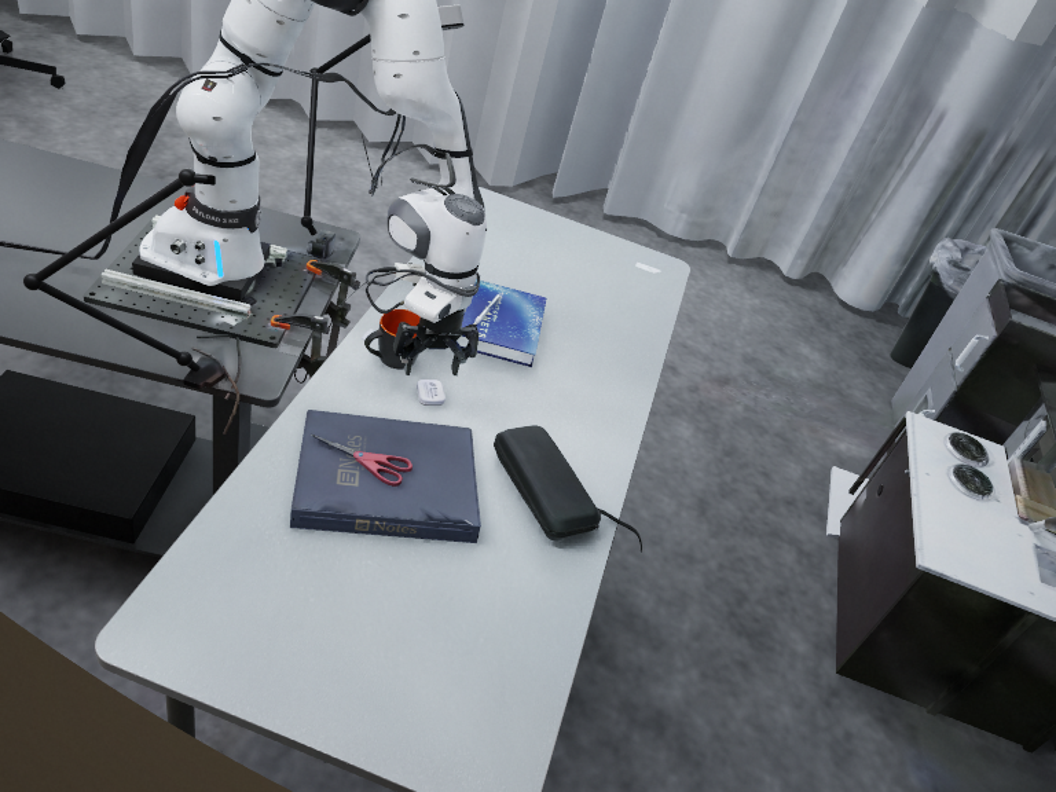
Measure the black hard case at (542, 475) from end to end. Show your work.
Actual span ≈ 22.7 cm
Edges: (512, 428), (580, 535)
Apparent span = √((580 - 512)² + (535 - 428)²) = 127 px
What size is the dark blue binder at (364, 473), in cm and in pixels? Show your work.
Actual span ≈ 29.2 cm
Edges: (297, 468), (477, 483)
Apparent span = √((477 - 297)² + (483 - 468)²) = 181 px
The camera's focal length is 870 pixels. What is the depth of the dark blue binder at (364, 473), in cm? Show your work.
Distance from the camera = focal length · actual span / apparent span = 870 · 29.2 / 181 = 140.4 cm
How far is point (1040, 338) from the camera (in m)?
2.498
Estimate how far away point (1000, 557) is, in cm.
209.5
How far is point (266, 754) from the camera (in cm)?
181.0
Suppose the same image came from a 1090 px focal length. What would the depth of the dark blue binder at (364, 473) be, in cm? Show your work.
Distance from the camera = focal length · actual span / apparent span = 1090 · 29.2 / 181 = 175.8 cm
